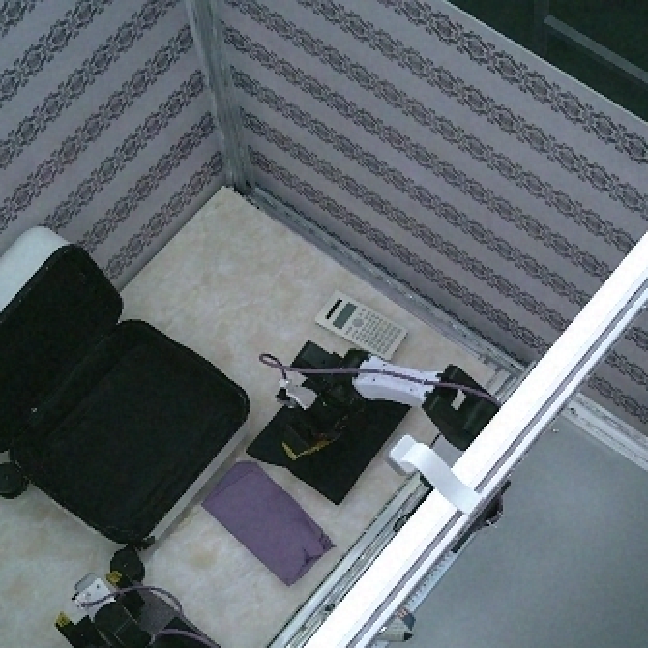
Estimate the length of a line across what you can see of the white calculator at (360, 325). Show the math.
Actual size: about 17.2 cm
Edge pixels: (324, 305), (399, 346)
Size in pixels = sqrt((399 - 324)^2 + (346 - 305)^2) = 85 px
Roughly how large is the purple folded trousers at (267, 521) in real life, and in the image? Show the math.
Actual size: about 24.6 cm
Edge pixels: (221, 478), (313, 564)
Size in pixels = sqrt((313 - 221)^2 + (564 - 478)^2) = 126 px
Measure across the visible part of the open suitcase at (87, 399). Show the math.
Actual size: about 42.1 cm
Edge pixels: (3, 496), (152, 326)
Size in pixels = sqrt((152 - 3)^2 + (496 - 326)^2) = 226 px
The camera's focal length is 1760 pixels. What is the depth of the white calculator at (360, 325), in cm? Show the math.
Depth = focal length * actual size / size in pixels = 1760 * 17.2 / 85 = 356.1 cm
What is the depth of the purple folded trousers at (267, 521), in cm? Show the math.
Depth = focal length * actual size / size in pixels = 1760 * 24.6 / 126 = 343.6 cm
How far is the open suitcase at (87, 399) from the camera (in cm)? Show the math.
Depth = focal length * actual size / size in pixels = 1760 * 42.1 / 226 = 327.9 cm
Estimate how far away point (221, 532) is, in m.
3.253
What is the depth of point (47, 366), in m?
3.237
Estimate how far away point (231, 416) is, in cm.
333.7
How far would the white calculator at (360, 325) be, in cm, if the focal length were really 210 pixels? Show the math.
Depth = focal length * actual size / size in pixels = 210 * 17.2 / 85 = 42.5 cm
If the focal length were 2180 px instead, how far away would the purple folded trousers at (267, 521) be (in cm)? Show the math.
Depth = focal length * actual size / size in pixels = 2180 * 24.6 / 126 = 425.6 cm
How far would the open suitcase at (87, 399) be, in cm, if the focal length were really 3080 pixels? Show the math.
Depth = focal length * actual size / size in pixels = 3080 * 42.1 / 226 = 573.8 cm
